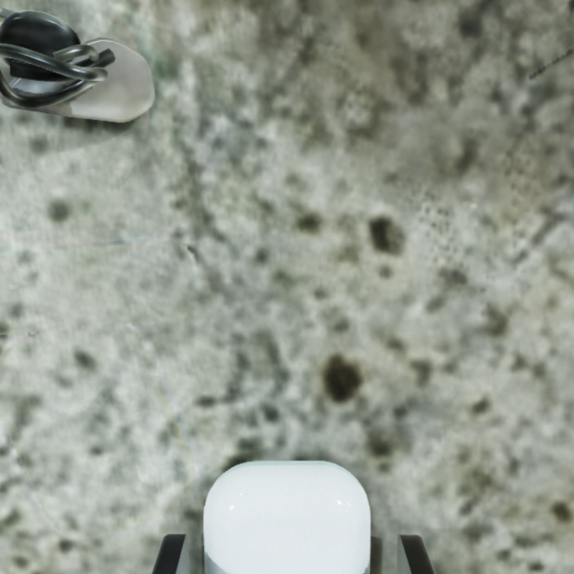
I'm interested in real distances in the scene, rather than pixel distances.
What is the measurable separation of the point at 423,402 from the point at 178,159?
9.4 centimetres

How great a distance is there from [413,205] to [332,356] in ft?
0.152

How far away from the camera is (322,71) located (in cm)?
16.6

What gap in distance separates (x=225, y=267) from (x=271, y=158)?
3.1cm

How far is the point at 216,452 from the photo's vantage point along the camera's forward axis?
17.9 centimetres

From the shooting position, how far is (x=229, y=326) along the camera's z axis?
174 mm

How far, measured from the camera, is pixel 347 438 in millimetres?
179

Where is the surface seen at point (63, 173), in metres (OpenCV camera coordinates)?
(-0.059, -0.030, 0.169)

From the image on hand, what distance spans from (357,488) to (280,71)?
0.360 feet

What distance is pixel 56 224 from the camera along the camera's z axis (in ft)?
0.560

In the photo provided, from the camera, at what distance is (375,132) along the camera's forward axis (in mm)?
168

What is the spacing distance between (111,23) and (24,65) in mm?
39

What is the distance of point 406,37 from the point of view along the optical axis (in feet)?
0.542

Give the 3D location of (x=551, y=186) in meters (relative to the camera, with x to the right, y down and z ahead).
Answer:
(0.070, -0.027, 0.170)

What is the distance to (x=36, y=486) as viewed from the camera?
180 millimetres

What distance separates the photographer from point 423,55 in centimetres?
16.6

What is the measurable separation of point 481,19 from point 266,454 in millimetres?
129

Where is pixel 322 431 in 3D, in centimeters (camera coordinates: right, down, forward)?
(1.0, 4.1, 17.8)
